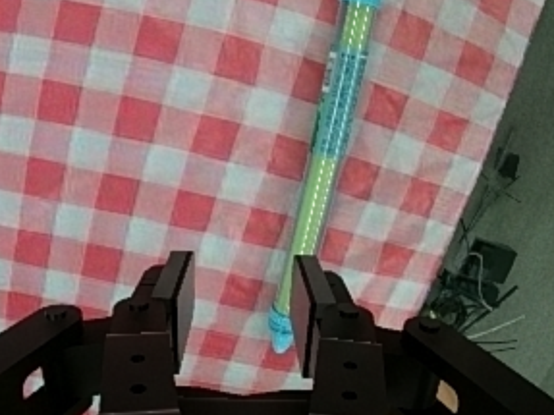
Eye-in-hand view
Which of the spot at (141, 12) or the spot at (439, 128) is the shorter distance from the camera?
the spot at (141, 12)
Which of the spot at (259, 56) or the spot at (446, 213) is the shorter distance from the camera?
the spot at (259, 56)
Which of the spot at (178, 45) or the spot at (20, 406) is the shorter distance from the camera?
the spot at (20, 406)
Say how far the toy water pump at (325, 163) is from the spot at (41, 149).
21.3 cm
